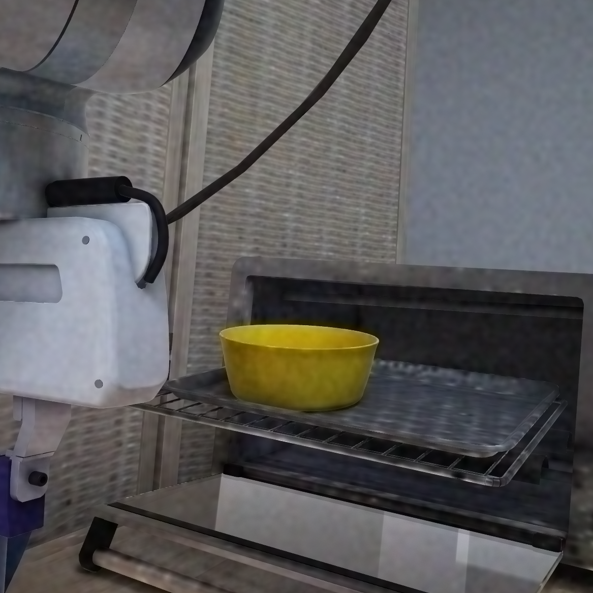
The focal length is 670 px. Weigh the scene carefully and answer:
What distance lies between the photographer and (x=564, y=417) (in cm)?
72.5

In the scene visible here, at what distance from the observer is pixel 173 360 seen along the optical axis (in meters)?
0.73

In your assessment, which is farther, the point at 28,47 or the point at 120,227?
the point at 120,227

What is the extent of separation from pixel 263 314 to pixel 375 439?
0.528ft

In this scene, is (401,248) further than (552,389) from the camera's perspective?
Yes

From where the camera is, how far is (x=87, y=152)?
0.32 m

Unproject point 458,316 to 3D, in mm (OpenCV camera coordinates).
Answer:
(188, 24, 785)

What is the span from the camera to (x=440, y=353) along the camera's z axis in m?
0.80

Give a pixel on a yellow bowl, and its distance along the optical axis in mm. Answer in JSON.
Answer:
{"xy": [265, 357], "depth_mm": 458}

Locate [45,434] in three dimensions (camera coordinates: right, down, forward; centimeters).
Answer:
(-10.8, 5.9, 28.8)

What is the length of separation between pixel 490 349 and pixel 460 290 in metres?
0.08

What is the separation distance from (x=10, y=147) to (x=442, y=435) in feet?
0.98

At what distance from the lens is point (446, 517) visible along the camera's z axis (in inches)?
20.21

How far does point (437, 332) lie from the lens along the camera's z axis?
0.80 meters

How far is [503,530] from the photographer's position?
1.614 ft

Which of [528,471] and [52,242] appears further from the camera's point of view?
[528,471]

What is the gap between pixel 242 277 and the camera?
0.63 meters

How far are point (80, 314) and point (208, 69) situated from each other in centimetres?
56.0
